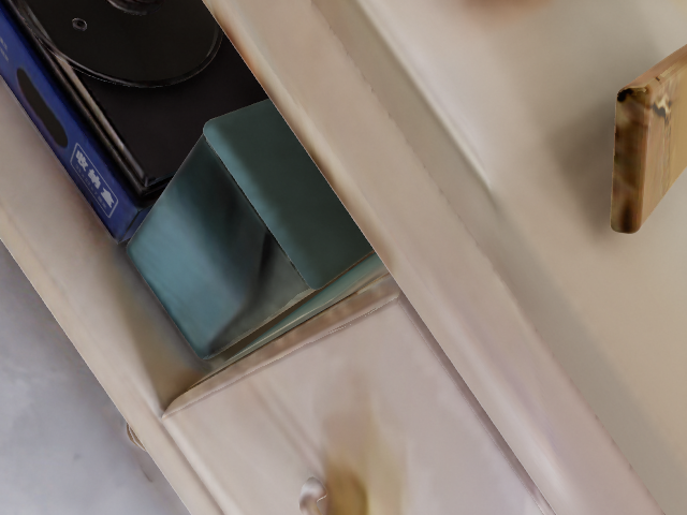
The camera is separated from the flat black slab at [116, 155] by 42.6 cm.
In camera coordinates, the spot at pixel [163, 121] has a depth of 44.3 cm.
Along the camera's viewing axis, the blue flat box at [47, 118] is 45.4 cm out.
